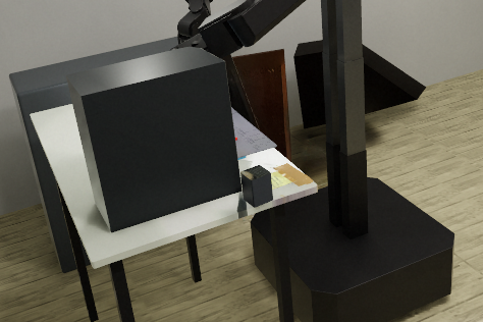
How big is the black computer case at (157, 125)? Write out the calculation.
Physical size: about 38.8 cm
Endpoints: (142, 57), (178, 211)
Apparent size = sqrt((178 - 142)^2 + (211 - 57)^2) = 158 px
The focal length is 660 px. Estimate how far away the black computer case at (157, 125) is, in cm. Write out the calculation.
Distance = focal length * physical size / apparent size = 660 * 38.8 / 158 = 162.1 cm
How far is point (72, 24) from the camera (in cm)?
313.9
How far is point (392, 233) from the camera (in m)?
2.44
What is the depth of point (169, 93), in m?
1.52
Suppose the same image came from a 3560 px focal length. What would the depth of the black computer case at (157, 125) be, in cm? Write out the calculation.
Distance = focal length * physical size / apparent size = 3560 * 38.8 / 158 = 874.2 cm
